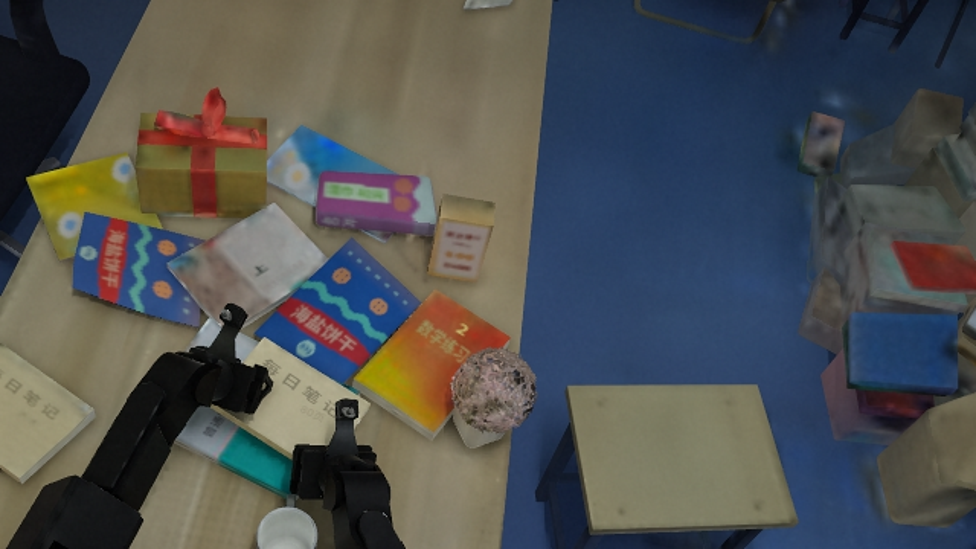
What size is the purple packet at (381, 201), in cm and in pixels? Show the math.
Real size ≈ 20.3 cm
Opposite edges: (317, 196), (434, 206)
Size in the image = sqrt((434 - 317)^2 + (206 - 196)^2) = 117 px
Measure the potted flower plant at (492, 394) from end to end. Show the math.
Real size ≈ 12.7 cm
Opposite edges: (472, 353), (510, 429)
Size in the image = sqrt((510 - 472)^2 + (429 - 353)^2) = 85 px
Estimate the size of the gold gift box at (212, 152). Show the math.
Real size ≈ 20.5 cm
Opposite edges: (137, 152), (266, 152)
Size in the image = 266 - 137 = 129 px
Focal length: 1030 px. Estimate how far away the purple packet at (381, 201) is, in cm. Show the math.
Distance = focal length * real size / size in the image = 1030 * 20.3 / 117 = 178.7 cm
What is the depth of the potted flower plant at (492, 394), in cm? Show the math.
Distance = focal length * real size / size in the image = 1030 * 12.7 / 85 = 153.9 cm
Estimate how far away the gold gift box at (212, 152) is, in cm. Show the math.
Distance = focal length * real size / size in the image = 1030 * 20.5 / 129 = 163.7 cm
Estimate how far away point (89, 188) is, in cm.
175.5
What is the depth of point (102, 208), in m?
1.736
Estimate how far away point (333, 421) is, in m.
1.515
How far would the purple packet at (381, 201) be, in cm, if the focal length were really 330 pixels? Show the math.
Distance = focal length * real size / size in the image = 330 * 20.3 / 117 = 57.3 cm
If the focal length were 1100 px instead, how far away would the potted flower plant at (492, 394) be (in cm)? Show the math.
Distance = focal length * real size / size in the image = 1100 * 12.7 / 85 = 164.4 cm
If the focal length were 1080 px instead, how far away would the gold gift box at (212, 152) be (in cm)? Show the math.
Distance = focal length * real size / size in the image = 1080 * 20.5 / 129 = 171.6 cm
